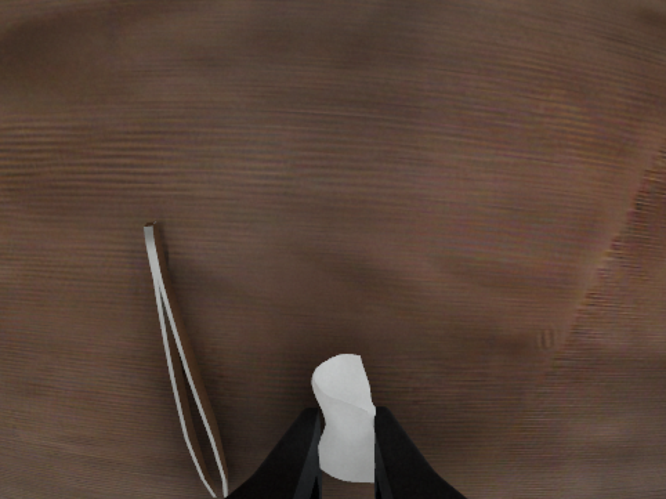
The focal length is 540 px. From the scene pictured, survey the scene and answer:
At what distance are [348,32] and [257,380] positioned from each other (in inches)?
3.25

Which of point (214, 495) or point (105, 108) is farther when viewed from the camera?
point (214, 495)

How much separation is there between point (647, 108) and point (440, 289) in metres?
0.062

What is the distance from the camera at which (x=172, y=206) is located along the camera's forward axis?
0.111 m

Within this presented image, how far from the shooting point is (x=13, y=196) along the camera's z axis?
110 millimetres

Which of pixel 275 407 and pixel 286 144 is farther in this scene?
pixel 275 407

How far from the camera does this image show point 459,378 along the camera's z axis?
12.7 cm

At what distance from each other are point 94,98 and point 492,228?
0.088 m

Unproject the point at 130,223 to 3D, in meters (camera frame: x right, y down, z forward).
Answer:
(-0.044, -0.006, 0.112)

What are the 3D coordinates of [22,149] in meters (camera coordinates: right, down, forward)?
(-0.069, -0.023, 0.106)

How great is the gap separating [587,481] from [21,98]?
185 mm

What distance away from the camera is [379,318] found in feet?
0.395

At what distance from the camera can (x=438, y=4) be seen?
94mm

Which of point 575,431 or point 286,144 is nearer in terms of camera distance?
point 286,144

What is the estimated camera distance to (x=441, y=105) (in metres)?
0.101

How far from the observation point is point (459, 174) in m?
0.107

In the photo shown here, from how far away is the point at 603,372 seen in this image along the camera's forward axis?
0.126 meters
